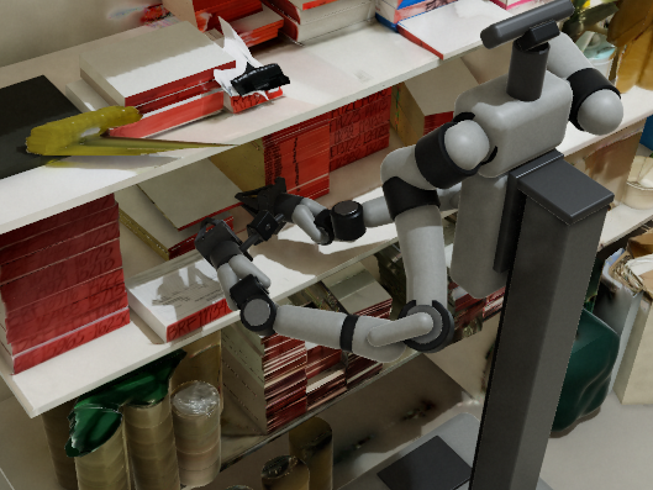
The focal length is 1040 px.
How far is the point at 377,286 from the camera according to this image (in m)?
2.269

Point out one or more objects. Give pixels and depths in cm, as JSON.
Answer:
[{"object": "crumpled white paper", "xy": [231, 38], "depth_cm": 183.2}]

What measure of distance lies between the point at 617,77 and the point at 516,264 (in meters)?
0.947

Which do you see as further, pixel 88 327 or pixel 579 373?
pixel 579 373

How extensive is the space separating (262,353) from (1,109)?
72.0 cm

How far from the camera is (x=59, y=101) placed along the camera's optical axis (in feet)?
5.767

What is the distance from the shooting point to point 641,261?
276.0 cm

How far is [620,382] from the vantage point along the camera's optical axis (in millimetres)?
2948

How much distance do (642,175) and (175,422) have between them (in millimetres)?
1599

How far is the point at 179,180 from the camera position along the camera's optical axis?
218.0 centimetres

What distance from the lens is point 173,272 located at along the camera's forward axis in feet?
6.610

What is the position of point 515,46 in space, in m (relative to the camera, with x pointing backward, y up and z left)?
(-1.651, 0.317, -0.301)

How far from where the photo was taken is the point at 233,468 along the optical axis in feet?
9.099

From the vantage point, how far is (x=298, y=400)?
2.279 meters

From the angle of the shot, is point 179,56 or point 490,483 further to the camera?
point 490,483

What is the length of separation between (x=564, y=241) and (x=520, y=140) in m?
0.183

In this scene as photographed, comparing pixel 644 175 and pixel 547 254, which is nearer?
pixel 547 254

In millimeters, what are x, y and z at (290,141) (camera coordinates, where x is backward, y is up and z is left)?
(-2114, 210, 72)
